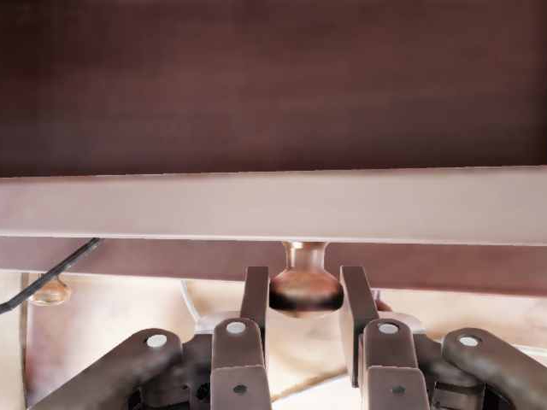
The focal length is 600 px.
The picture puts point column 255, row 24 at a depth of 23.9 cm.
Along the camera's viewing axis, point column 102, row 280 is 90.9 cm out.
The front-to-back separation from point column 467, row 266 back to point column 38, row 350 is 72.6 cm.
The camera is separated from point column 251, row 380 by 12.2 cm.
From the lens, point column 355, row 65 is about 22.4 cm away.
Point column 251, row 380 lies at a distance from point column 102, row 280 of about 83.1 cm.
Straight-line distance, point column 467, row 266 to point column 255, row 24: 12.5 cm.
